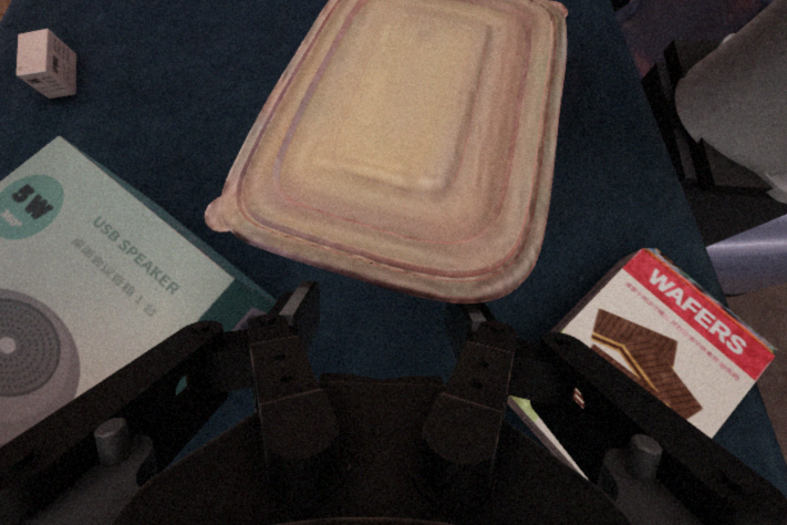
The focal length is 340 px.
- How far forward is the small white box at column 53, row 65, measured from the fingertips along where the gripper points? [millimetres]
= 229
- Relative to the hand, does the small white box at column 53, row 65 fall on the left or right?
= left
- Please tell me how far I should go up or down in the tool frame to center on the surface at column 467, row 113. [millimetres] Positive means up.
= 83
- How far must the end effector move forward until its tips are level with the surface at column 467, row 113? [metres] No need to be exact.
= 0.02
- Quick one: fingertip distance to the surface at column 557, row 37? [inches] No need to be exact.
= 6
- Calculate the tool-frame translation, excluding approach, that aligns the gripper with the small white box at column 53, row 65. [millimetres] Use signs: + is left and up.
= 327, 152
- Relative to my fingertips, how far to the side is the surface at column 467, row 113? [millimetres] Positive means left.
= -38
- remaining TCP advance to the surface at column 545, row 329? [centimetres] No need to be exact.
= 10
